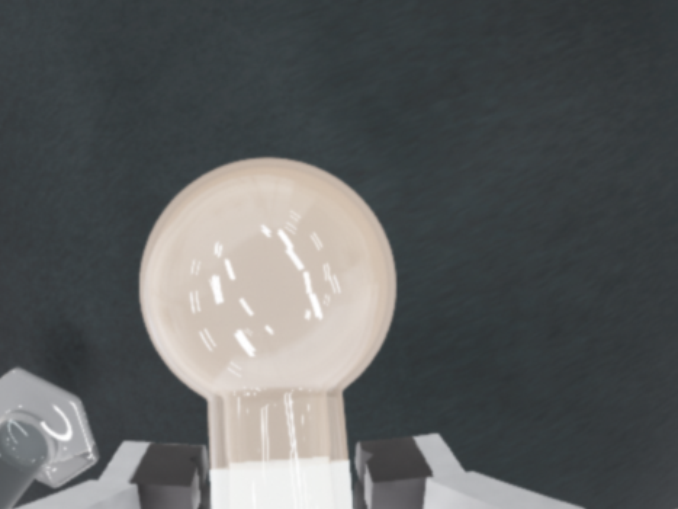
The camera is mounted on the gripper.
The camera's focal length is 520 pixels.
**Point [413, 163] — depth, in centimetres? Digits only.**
18.9

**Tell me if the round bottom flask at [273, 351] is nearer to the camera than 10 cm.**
yes

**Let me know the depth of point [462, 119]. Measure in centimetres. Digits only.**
18.7

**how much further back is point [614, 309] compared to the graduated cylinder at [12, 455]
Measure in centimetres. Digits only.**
4.8

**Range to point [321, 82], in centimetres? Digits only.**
18.0

